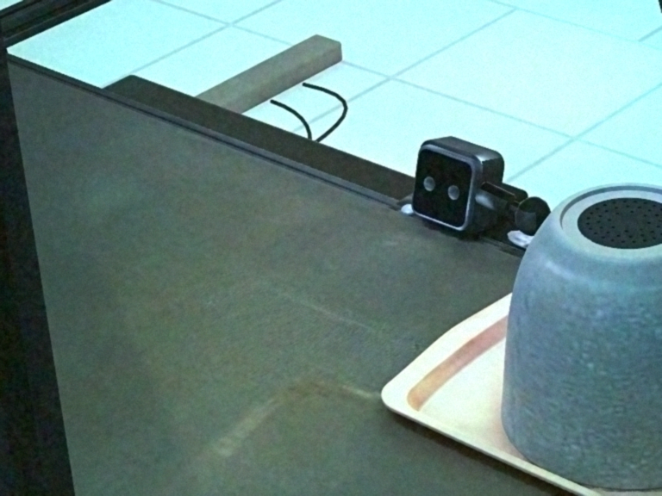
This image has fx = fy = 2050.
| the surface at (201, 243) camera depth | 1187 mm. |
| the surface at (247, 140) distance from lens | 1852 mm. |
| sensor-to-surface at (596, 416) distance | 940 mm. |
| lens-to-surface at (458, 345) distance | 1055 mm. |
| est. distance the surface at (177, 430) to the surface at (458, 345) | 151 mm. |
